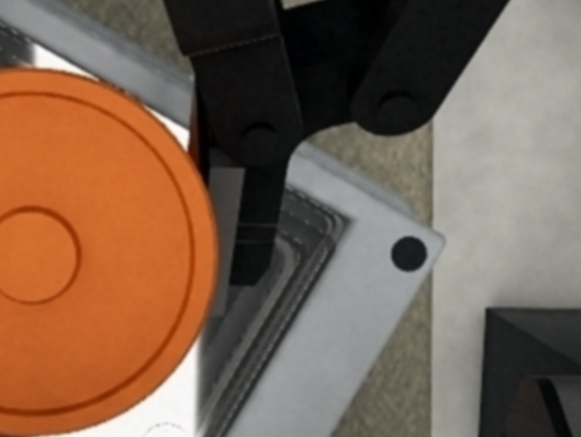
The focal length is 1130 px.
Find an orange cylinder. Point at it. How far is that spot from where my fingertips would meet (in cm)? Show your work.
Where the fingertips would meet: pixel (135, 390), depth ~ 13.0 cm
Orange cylinder: pixel (17, 230), depth ~ 14.5 cm
Ahead = object depth - fingertip depth = 14.5 - 13.0 = 1.5 cm
Right of the fingertips ~ -1.5 cm
Down from the fingertips ~ -1.8 cm
Straight-line distance = sqrt(ahead**2 + right**2 + down**2) = sqrt(1.5**2 + (-1.5)**2 + (-1.8)**2) = 2.8 cm
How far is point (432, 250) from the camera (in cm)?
26.0
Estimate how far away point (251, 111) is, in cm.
15.4
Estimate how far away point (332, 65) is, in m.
0.154
